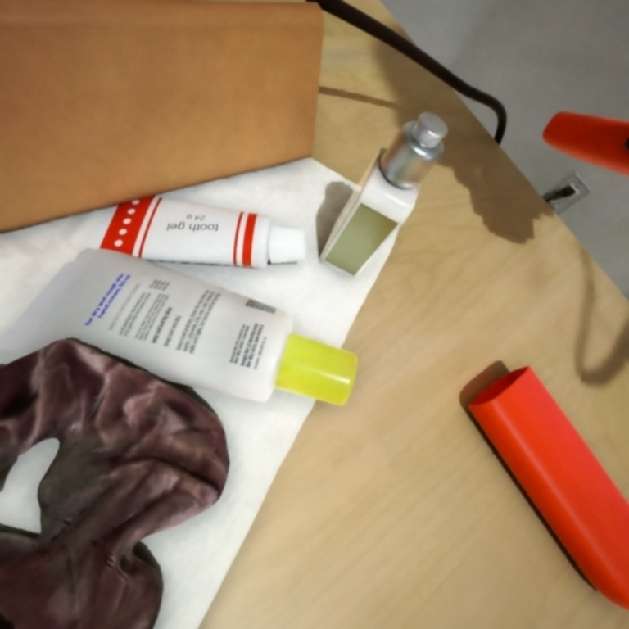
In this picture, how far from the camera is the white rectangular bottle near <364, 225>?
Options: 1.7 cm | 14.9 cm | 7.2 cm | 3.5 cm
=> 14.9 cm
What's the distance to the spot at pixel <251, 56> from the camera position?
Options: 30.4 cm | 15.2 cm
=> 15.2 cm
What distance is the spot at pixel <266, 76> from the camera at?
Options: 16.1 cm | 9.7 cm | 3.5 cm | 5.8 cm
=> 16.1 cm
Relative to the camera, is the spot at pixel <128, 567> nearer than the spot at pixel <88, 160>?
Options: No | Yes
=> Yes
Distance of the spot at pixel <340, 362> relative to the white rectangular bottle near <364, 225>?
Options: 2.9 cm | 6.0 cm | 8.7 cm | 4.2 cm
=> 6.0 cm
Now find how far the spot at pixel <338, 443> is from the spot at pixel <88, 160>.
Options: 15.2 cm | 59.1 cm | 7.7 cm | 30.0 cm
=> 15.2 cm
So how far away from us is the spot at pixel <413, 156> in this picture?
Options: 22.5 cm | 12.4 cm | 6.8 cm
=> 12.4 cm
